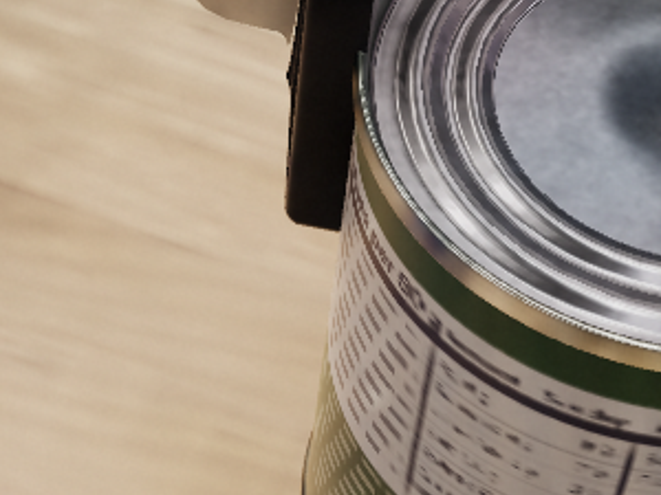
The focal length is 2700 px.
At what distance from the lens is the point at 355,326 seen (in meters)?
0.28

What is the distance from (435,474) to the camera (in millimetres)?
273

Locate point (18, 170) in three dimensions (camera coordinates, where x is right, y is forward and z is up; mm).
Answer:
(-54, 472, 13)

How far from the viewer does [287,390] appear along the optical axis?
448 millimetres

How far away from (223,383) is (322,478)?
147mm

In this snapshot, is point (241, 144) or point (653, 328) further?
point (241, 144)

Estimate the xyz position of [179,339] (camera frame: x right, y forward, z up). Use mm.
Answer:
(-25, 453, -16)

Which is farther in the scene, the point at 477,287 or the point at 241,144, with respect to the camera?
the point at 241,144

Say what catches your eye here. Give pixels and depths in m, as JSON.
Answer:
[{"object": "tin can", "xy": [613, 476], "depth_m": 0.259}]

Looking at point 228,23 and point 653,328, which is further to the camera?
point 228,23

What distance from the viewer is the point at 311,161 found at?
0.28 metres

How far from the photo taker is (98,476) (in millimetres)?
434

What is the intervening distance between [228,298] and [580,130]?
20.3cm

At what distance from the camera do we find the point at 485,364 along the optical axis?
0.26m

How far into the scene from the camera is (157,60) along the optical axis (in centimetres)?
49.1

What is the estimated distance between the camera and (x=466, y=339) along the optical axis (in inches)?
10.04

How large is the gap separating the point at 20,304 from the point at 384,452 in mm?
184

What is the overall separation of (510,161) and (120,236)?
0.701ft
